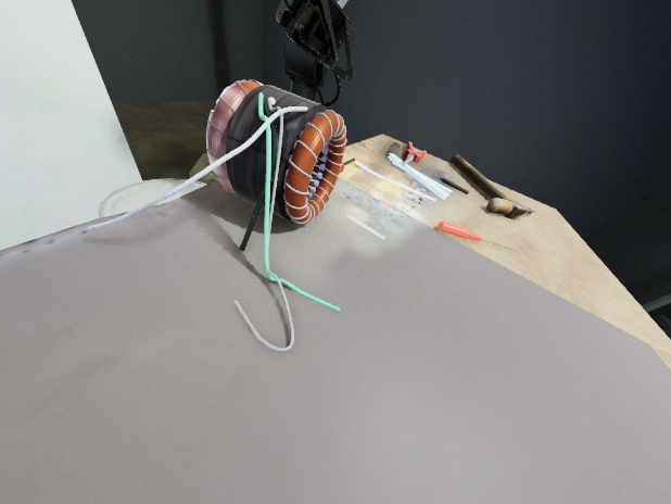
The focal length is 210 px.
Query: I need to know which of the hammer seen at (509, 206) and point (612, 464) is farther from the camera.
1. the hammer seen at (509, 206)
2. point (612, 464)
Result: 1
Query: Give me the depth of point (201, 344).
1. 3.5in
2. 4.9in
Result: 2
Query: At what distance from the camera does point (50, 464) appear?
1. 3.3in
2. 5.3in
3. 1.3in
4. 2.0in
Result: 1
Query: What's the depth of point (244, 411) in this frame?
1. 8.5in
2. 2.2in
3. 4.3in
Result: 3
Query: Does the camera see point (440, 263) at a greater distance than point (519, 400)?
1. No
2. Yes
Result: 2
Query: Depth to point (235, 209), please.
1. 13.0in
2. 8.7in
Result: 2
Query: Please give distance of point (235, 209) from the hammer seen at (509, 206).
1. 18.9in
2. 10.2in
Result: 1
